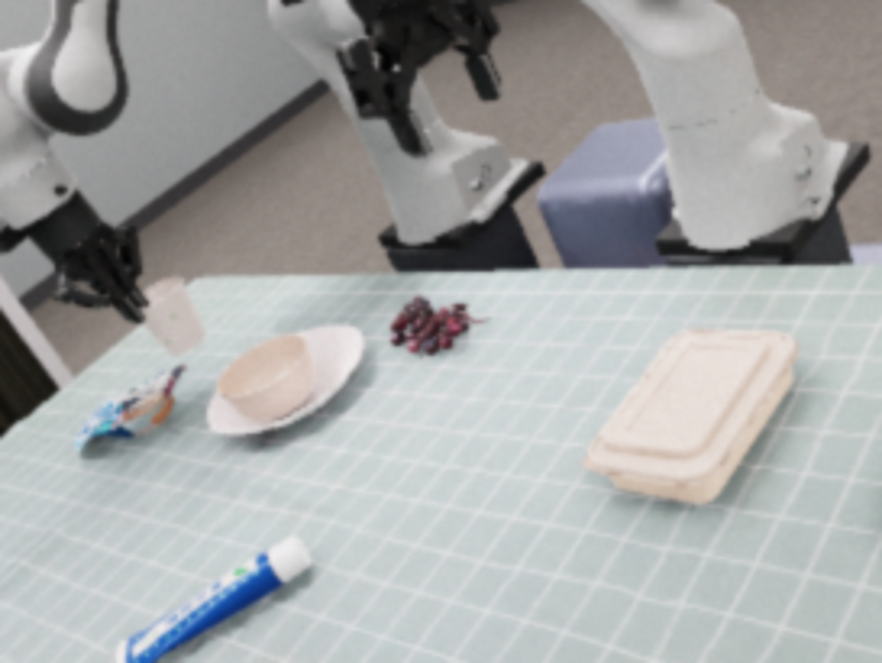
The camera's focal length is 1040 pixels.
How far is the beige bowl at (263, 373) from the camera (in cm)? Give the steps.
Actual span ≈ 10.4 cm
Edge pixels: (228, 400), (312, 358)
Span in the image = √((312 − 228)² + (400 − 358)²) = 94 px
Depth = focal length × actual span / span in the image = 1040 × 10.4 / 94 = 115.1 cm
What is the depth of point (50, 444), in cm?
141.3
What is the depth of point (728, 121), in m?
1.05
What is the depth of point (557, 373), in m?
1.06
